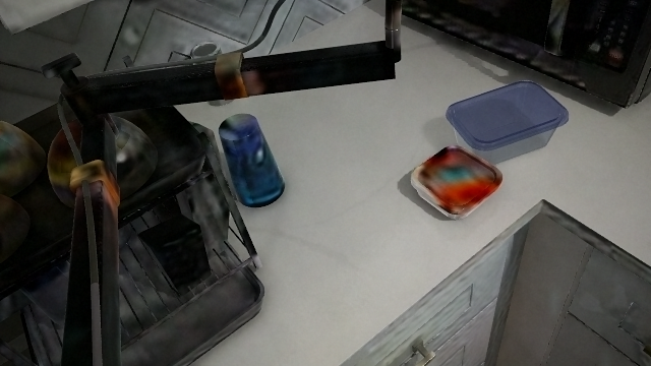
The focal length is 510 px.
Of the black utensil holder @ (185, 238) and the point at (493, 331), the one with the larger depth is the point at (493, 331).
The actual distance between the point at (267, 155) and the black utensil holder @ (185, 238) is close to 8 inches.
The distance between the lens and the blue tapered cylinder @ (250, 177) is 30 inches.
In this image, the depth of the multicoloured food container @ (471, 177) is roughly 29 inches.
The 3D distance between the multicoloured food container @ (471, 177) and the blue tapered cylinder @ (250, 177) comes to 13 inches.
